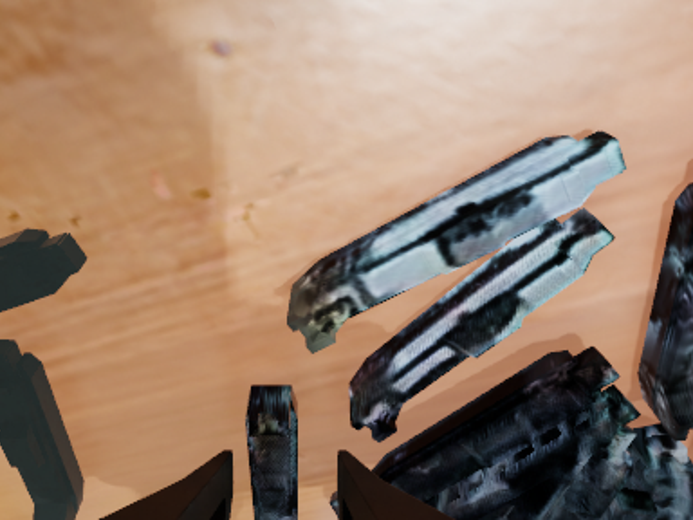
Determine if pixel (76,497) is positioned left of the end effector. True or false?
true

